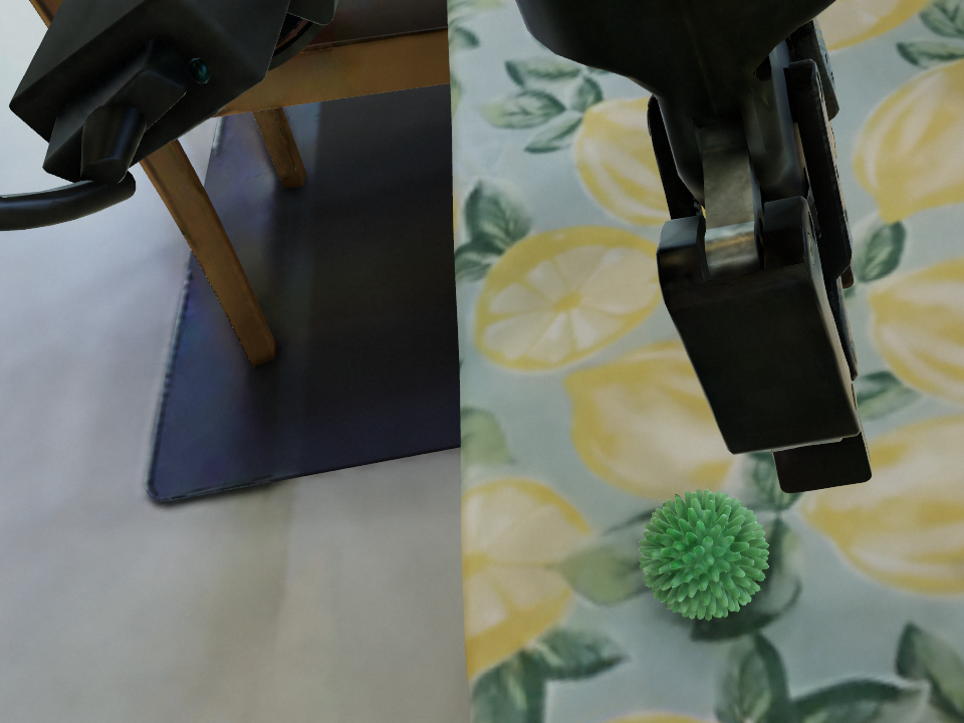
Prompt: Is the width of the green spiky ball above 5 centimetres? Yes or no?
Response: no

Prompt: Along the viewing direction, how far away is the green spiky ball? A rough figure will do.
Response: about 44 centimetres

